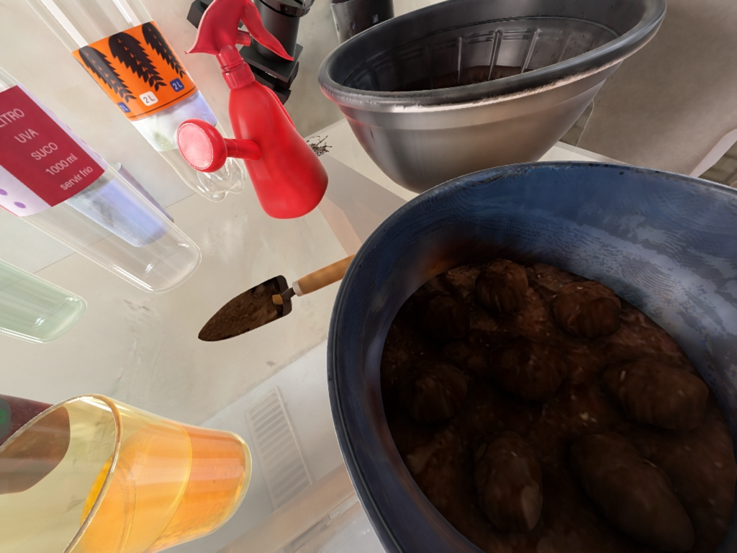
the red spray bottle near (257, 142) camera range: 30.6cm
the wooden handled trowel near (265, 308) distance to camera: 28.8cm
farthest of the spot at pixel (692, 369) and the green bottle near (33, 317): the green bottle near (33, 317)
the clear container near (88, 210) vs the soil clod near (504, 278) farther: the clear container
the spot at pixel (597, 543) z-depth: 9.2cm
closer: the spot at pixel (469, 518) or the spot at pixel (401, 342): the spot at pixel (469, 518)
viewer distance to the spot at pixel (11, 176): 20.9cm
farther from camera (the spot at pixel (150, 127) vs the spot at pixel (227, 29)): the spot at pixel (150, 127)
